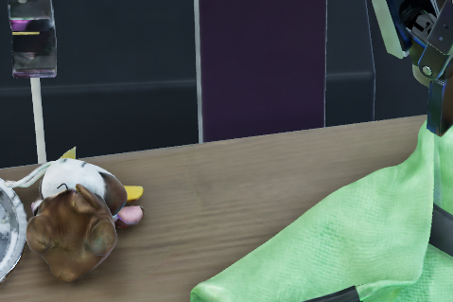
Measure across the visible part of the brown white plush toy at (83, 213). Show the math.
Actual size ≈ 5.4 cm
Endpoints: (58, 160), (105, 258)
Size in pixels = √((105 - 58)² + (258 - 160)²) = 109 px
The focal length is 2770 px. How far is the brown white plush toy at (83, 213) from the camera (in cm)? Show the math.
Distance from the camera = focal length · actual size / size in pixels = 2770 · 5.4 / 109 = 137.2 cm
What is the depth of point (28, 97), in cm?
203.4
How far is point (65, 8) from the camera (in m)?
2.09
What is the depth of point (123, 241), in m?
1.36
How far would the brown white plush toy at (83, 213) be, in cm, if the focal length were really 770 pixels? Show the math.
Distance from the camera = focal length · actual size / size in pixels = 770 · 5.4 / 109 = 38.1 cm
